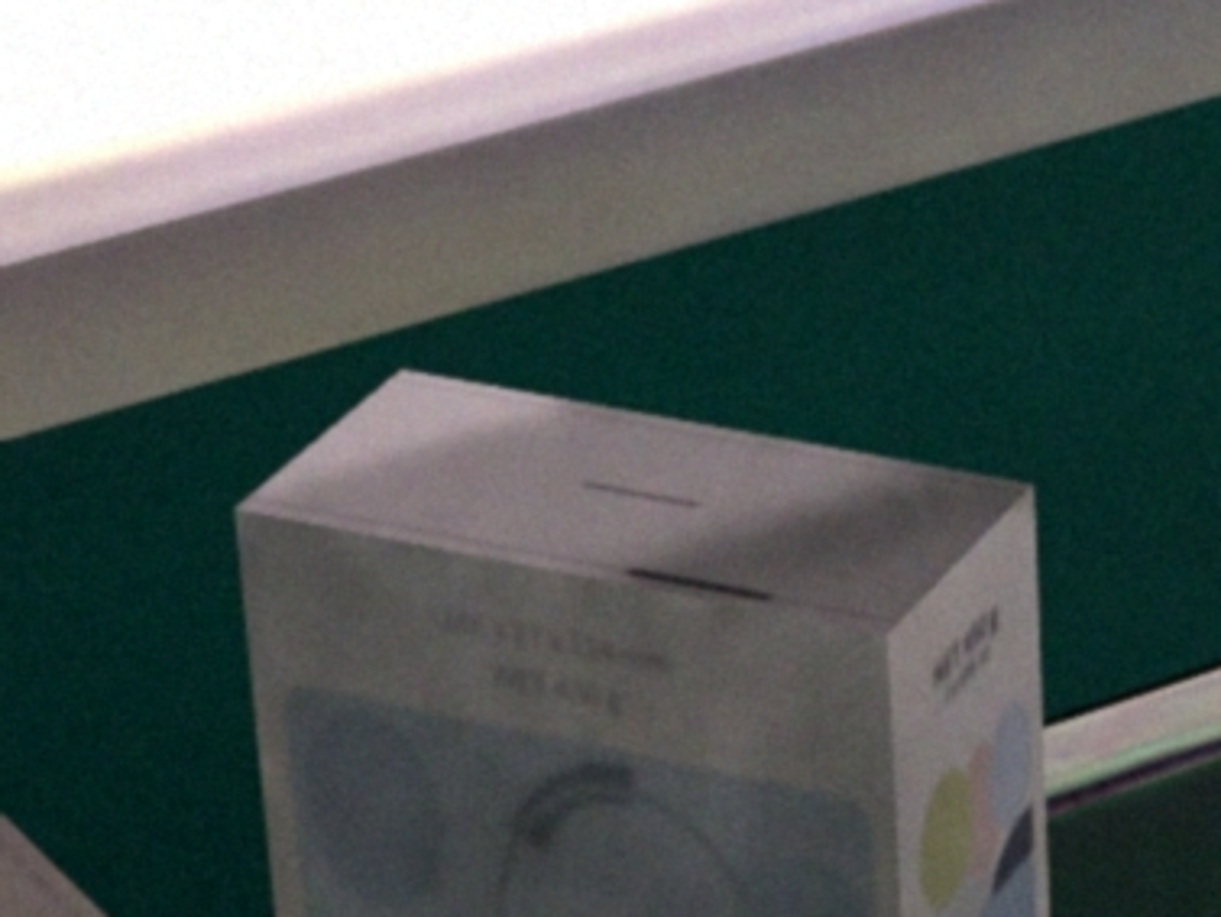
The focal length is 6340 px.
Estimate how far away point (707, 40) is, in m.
1.297
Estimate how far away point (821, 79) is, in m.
1.308
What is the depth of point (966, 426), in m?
2.138
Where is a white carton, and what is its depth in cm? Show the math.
Pixel: (762, 905)
Endpoints: (265, 808), (1045, 780)
Span in pixels = sqrt((1045 - 265)**2 + (808 - 780)**2) = 781 px
True span ~ 20.6 cm
Distance = focal length * true span / span in pixels = 6340 * 20.6 / 781 = 167.2 cm
